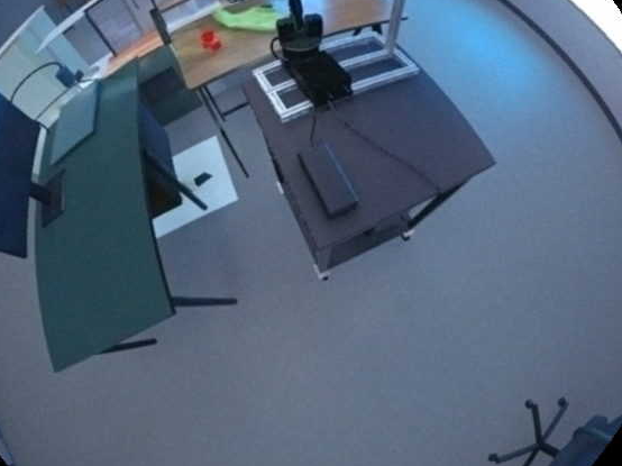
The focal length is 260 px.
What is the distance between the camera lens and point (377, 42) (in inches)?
23.03

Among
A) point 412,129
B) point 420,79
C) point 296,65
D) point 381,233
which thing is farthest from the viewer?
point 381,233

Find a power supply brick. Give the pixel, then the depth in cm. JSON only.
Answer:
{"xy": [318, 166], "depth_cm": 46.8}

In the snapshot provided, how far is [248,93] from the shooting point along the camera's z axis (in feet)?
1.847

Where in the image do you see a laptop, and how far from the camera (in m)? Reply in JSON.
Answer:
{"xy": [74, 126], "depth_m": 0.677}

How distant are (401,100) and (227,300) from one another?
0.948 meters

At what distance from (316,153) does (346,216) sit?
13.0 centimetres

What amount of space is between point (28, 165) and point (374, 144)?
109.6 cm

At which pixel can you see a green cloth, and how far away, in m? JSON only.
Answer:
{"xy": [254, 16], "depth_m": 0.671}

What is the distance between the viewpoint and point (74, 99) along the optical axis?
2.378 feet

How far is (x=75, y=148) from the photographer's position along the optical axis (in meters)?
0.676

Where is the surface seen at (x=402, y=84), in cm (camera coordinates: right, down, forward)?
(23.2, -36.5, 55.6)

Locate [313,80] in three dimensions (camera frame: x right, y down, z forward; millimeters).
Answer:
(8, -308, 471)

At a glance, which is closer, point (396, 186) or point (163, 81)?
point (396, 186)

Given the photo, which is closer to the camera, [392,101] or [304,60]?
[304,60]

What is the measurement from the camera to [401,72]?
0.533 metres

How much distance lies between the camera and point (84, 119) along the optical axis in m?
0.679

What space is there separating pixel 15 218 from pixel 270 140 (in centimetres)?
81.5

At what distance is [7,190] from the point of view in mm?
396

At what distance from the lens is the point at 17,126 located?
0.439 metres
